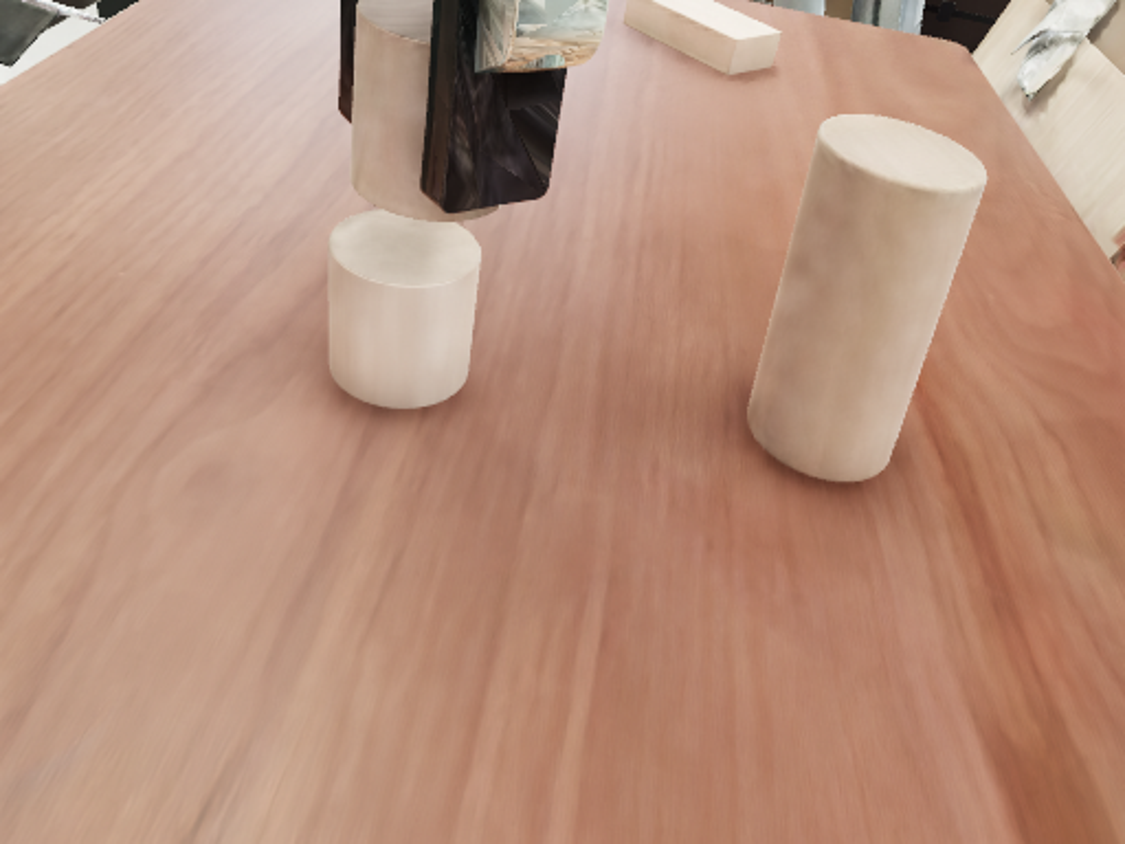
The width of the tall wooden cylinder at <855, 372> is 3.0 cm.
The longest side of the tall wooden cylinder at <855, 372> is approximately 7.0 cm.
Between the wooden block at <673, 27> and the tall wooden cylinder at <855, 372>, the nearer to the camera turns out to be the tall wooden cylinder.
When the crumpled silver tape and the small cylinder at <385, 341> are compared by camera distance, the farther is the crumpled silver tape.
